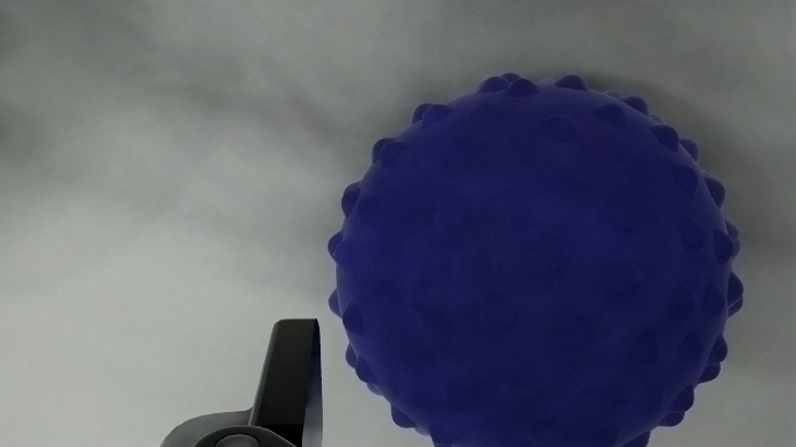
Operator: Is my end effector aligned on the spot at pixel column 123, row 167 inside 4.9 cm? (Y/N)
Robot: N.
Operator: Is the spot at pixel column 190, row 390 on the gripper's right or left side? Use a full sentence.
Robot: Compared with the jaws, the spot at pixel column 190, row 390 is off to the left.
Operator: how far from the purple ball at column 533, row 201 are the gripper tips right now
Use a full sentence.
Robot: Measured from the fingertips, the purple ball at column 533, row 201 is 2.4 cm away.
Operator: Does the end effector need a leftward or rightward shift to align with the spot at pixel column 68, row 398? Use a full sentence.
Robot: From the hand's current position, the spot at pixel column 68, row 398 is to the left.
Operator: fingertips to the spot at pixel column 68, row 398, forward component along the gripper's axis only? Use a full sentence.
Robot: Depth-wise, along the approach, the spot at pixel column 68, row 398 lies in front of the fingers by 7.7 cm.
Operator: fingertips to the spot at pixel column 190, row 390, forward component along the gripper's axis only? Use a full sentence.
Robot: Counting only the direction the gripper points, the spot at pixel column 190, row 390 is ahead of the jaw tips by 7.7 cm.
